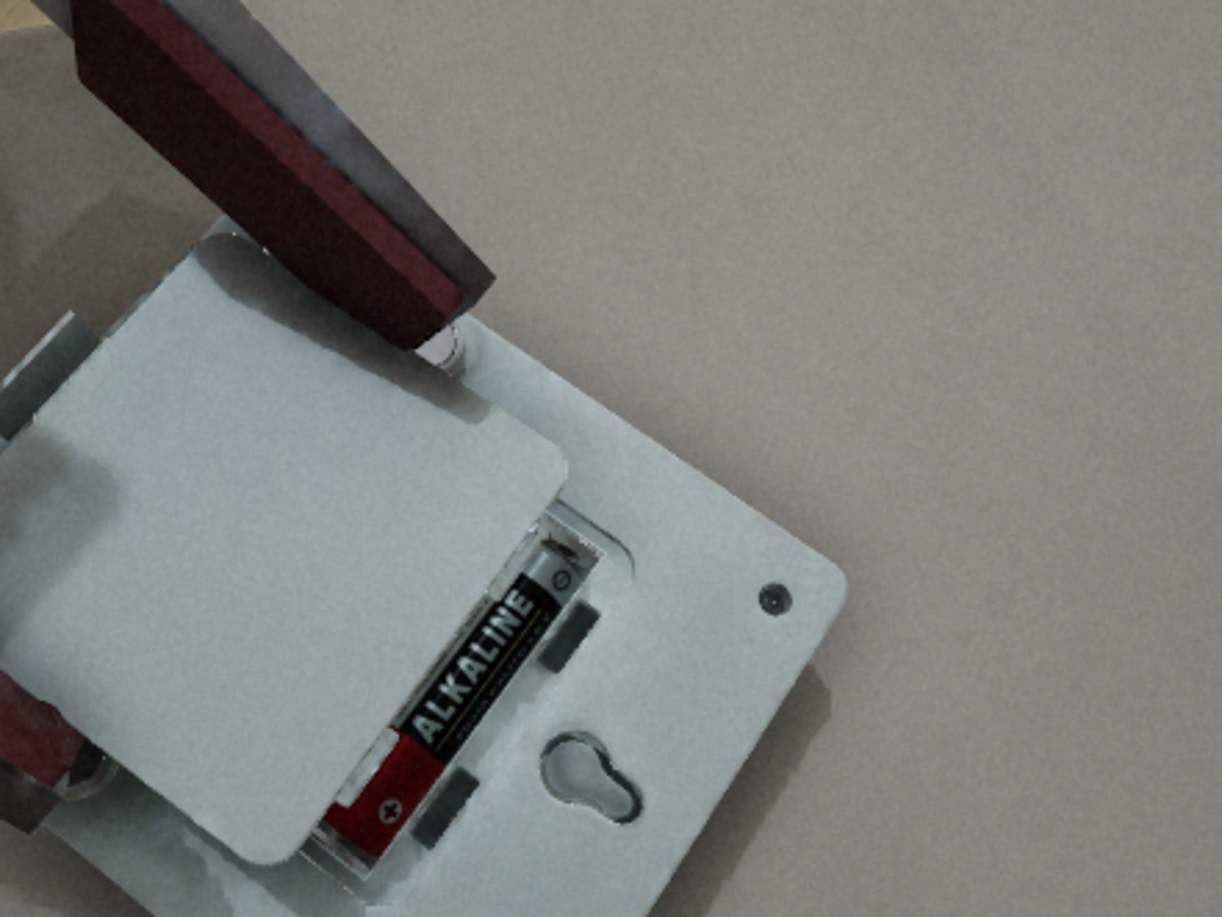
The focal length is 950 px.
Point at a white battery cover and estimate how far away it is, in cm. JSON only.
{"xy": [139, 527], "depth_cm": 9.7}
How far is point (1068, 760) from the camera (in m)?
0.144
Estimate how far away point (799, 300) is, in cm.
16.5
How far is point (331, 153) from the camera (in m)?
0.085
